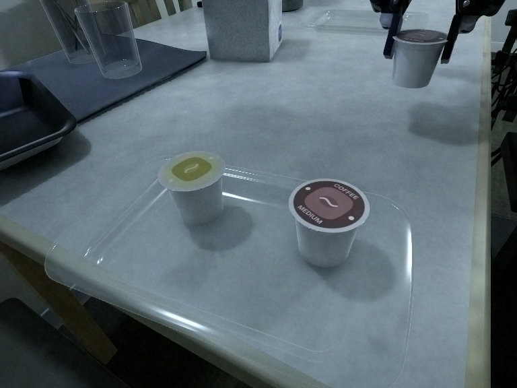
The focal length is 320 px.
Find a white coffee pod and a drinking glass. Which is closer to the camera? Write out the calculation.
White coffee pod: pixel (410, 58), depth ≈ 29.8 cm
Drinking glass: pixel (117, 56), depth ≈ 49.5 cm
Depths: 29.8 < 49.5
Answer: white coffee pod
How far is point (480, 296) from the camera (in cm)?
20.1
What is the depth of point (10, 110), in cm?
43.4
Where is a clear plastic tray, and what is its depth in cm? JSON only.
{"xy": [370, 19], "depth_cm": 69.7}
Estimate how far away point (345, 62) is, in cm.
52.4
